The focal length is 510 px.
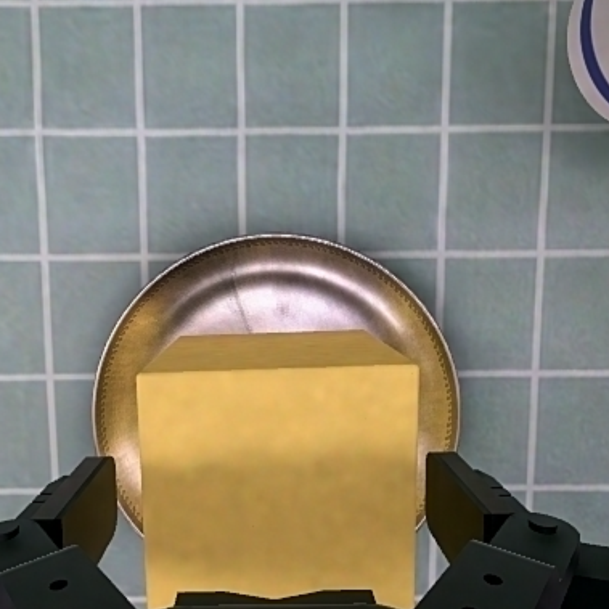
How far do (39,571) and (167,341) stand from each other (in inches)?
5.02

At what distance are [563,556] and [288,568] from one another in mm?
72

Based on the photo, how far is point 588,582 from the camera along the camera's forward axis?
9.3 centimetres

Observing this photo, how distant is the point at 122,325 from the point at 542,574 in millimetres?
152

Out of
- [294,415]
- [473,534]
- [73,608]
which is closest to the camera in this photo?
[73,608]

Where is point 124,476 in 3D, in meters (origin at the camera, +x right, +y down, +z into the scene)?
(-0.070, 0.067, 0.194)

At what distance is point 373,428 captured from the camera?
13.5 cm

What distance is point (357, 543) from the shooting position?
0.137m

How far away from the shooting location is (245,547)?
13.5 cm

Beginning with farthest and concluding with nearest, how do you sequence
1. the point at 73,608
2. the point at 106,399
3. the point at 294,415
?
1. the point at 106,399
2. the point at 294,415
3. the point at 73,608

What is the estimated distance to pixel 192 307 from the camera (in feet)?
0.645

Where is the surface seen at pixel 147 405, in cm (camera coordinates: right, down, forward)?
(-4.1, 2.6, 13.0)

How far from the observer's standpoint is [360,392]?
134mm

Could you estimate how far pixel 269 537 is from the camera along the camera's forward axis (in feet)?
0.444

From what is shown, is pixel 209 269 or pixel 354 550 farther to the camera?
pixel 209 269

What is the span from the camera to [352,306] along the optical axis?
0.202 metres

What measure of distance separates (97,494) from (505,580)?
0.092 meters

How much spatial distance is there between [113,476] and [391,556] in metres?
0.077

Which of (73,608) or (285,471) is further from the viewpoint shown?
(285,471)

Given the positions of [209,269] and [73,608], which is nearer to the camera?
[73,608]

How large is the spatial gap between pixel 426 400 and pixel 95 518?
0.425 ft

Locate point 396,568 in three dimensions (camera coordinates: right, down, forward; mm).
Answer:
(24, 70, 139)

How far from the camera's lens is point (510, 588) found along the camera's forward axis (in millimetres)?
73
